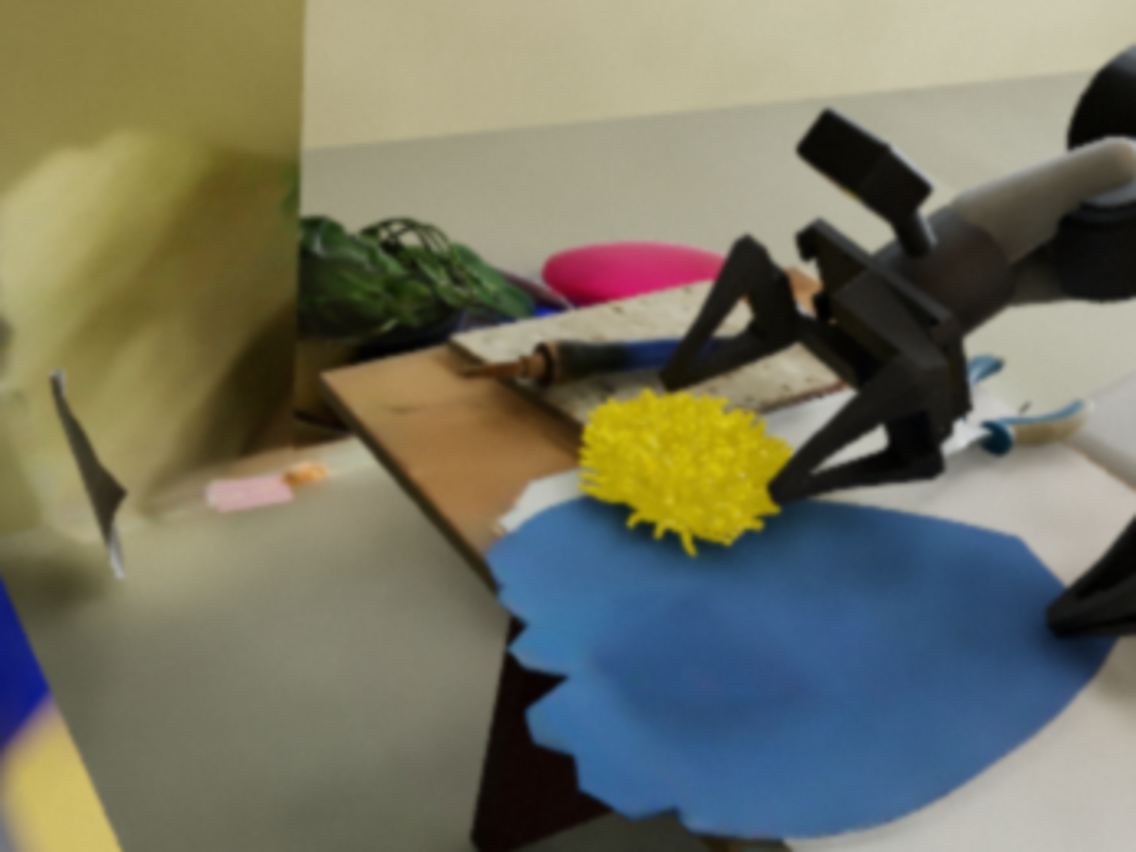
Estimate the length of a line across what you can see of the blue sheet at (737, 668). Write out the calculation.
True span ~ 24.6 cm
Edges: (519, 665), (1096, 673)
Span in the image = sqrt((1096 - 519)**2 + (673 - 665)**2) = 577 px
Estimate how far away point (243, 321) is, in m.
0.947
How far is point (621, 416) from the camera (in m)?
0.565
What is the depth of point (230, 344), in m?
0.953
